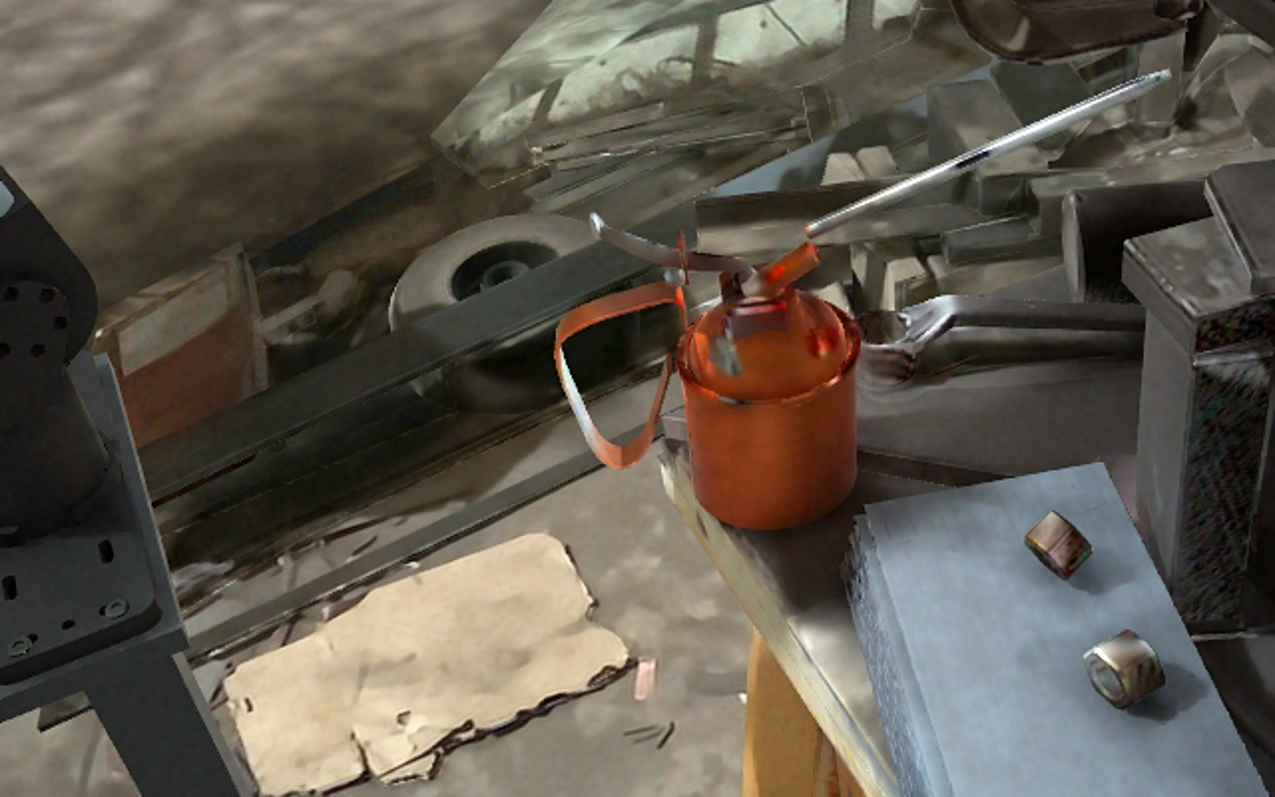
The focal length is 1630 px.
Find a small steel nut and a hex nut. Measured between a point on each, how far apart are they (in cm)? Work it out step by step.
Small steel nut: pixel (1120, 660), depth ≈ 52.5 cm
Hex nut: pixel (1070, 544), depth ≈ 56.7 cm
Offset in the image plane ≈ 3.4 cm
Depth offset = 56.7 - 52.5 = 4.2 cm
Straight-line distance = √(offset in the image plane² + depth offset²) = √(3.4² + 4.2²) = 5.4 cm
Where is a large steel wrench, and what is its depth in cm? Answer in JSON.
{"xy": [921, 327], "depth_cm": 71.7}
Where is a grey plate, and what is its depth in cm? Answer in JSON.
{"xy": [897, 640], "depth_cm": 57.7}
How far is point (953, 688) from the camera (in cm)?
55.2
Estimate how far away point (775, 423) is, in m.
0.626
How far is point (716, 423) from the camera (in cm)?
63.7
